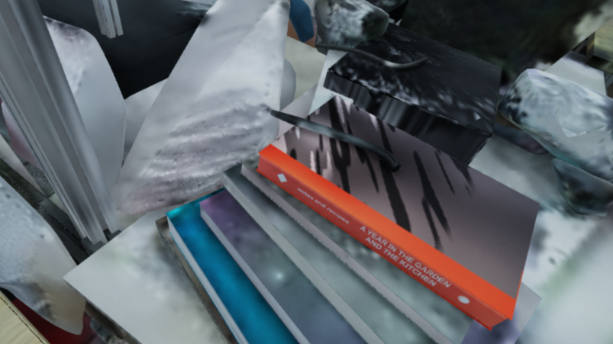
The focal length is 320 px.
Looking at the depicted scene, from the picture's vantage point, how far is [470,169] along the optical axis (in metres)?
0.338

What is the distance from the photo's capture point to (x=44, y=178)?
1.943 ft

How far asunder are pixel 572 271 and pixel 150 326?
0.558 meters

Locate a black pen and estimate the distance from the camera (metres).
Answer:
[295, 121], 0.323 metres

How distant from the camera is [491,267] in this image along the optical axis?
0.259 metres

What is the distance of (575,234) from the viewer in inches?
21.40

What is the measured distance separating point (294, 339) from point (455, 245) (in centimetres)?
15.3

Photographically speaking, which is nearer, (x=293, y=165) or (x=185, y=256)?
(x=293, y=165)

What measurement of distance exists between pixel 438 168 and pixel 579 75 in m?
0.964

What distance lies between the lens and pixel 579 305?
450 mm

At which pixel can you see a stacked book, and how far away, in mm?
(207, 253), 307 mm

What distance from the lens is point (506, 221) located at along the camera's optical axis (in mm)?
298

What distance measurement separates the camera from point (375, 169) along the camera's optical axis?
30.9 cm

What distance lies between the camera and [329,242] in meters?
0.277

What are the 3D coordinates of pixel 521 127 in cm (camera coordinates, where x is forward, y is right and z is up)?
(61.9, 37.5, 7.6)

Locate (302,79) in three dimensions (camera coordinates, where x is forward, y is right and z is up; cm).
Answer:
(104.6, -1.8, 29.0)

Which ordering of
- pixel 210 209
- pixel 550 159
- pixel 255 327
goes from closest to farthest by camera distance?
1. pixel 255 327
2. pixel 210 209
3. pixel 550 159

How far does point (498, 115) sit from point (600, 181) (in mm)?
182

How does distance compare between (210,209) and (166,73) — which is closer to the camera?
(210,209)
